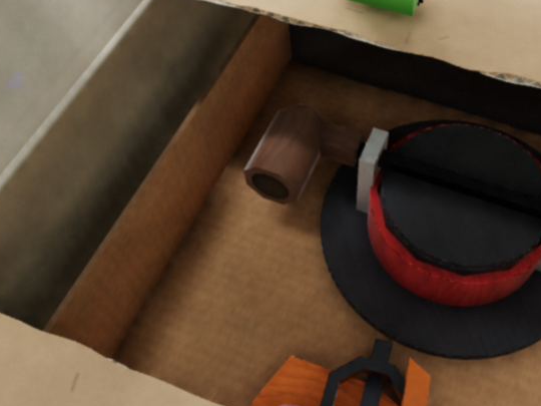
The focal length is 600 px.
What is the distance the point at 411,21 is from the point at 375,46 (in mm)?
120

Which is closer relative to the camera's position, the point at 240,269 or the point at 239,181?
the point at 240,269

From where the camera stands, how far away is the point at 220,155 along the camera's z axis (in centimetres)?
29.6

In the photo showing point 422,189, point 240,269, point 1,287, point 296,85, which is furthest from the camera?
point 296,85

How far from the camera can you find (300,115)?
0.842 feet

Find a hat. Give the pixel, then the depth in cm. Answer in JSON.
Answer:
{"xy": [437, 274], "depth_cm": 23.5}

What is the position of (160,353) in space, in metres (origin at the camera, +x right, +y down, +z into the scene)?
(-0.046, 0.063, 0.260)

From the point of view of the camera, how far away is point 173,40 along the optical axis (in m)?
0.28

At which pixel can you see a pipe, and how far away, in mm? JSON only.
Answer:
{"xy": [306, 127], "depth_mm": 254}

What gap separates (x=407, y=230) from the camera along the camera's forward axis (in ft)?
0.79

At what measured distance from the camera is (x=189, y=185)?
27.6 centimetres

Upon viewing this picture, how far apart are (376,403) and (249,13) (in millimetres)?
220

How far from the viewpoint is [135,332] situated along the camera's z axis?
266 mm

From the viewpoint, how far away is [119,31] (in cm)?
24.0

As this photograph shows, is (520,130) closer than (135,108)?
No

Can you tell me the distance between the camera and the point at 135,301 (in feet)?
0.87

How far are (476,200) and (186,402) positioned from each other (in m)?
0.14

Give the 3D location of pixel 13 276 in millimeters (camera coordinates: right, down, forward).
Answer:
(-93, 27, 228)

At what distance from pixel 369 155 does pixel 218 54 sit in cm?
11.6
